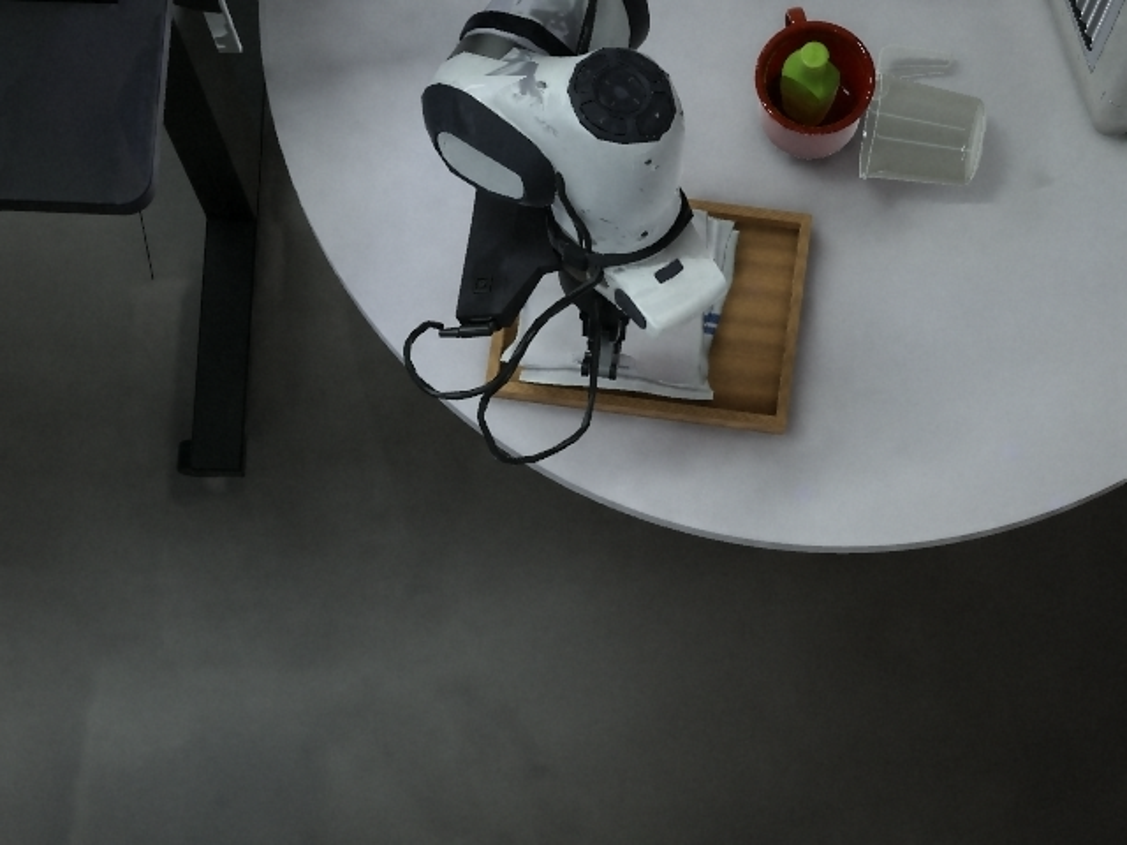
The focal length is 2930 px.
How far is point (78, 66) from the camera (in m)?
2.047
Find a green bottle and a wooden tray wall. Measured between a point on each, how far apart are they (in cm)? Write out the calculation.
Green bottle: pixel (802, 81), depth ≈ 220.6 cm
Wooden tray wall: pixel (740, 419), depth ≈ 221.5 cm
Offset in the image plane ≈ 25.8 cm
Depth offset = 221.5 - 220.6 = 0.9 cm
Straight-line distance = √(offset in the image plane² + depth offset²) = √(25.8² + 0.9²) = 25.8 cm
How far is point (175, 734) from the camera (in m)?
2.942
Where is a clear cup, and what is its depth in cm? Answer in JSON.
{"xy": [955, 125], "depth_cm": 221.7}
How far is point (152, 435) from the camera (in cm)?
301.5
